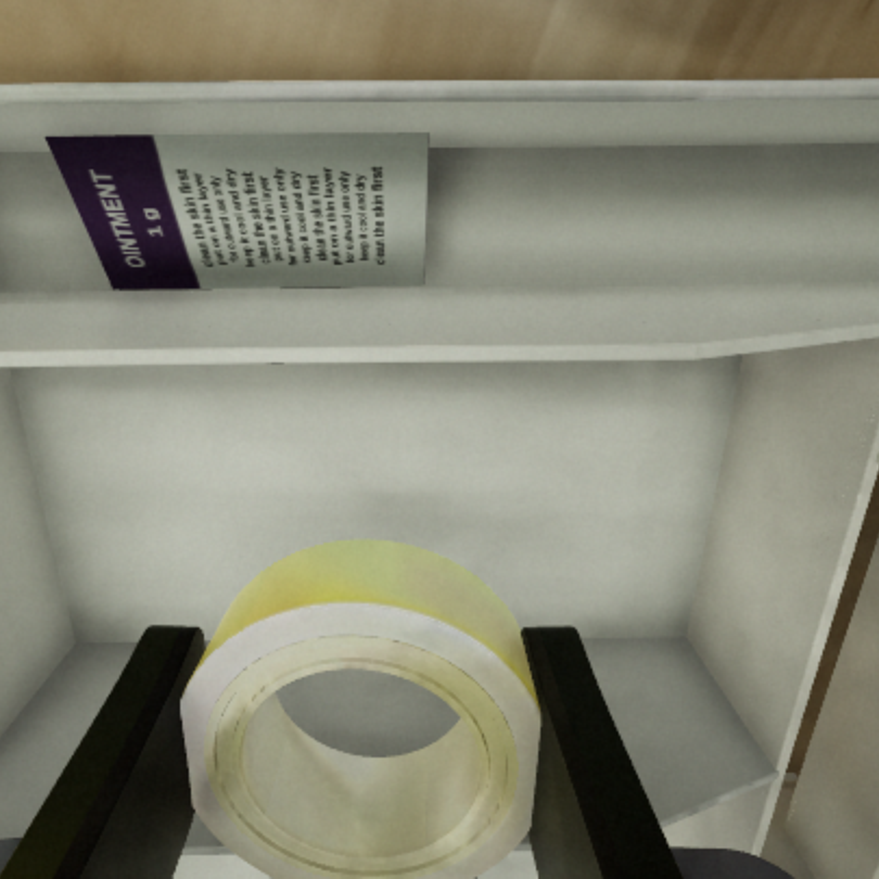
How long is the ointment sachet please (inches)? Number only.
2.4

